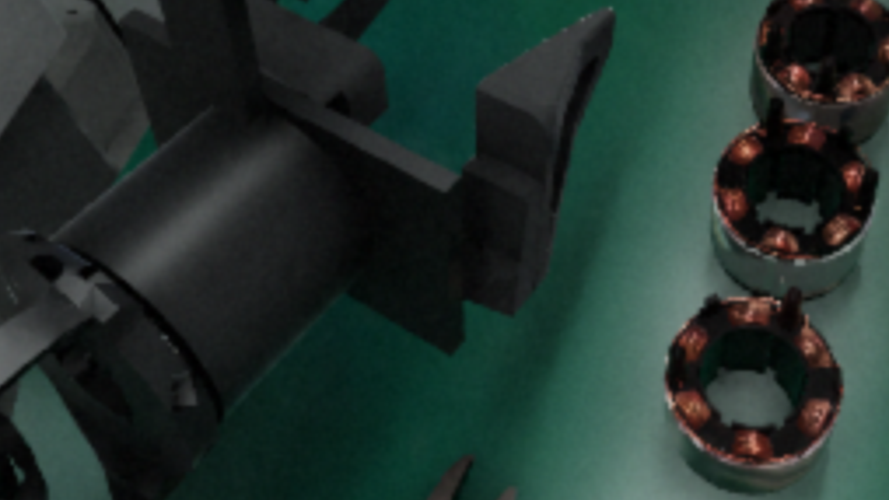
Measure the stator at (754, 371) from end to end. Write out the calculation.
Real span: about 5.6 cm
Edges: (754, 297), (754, 496)
Apparent span = 496 - 297 = 199 px
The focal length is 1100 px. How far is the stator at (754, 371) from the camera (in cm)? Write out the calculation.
Distance from the camera = focal length * real span / apparent span = 1100 * 5.6 / 199 = 31.0 cm
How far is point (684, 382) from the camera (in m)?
0.31
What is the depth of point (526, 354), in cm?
35.7
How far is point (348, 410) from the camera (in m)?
0.35
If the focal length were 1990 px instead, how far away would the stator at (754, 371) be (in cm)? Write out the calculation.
Distance from the camera = focal length * real span / apparent span = 1990 * 5.6 / 199 = 56.0 cm
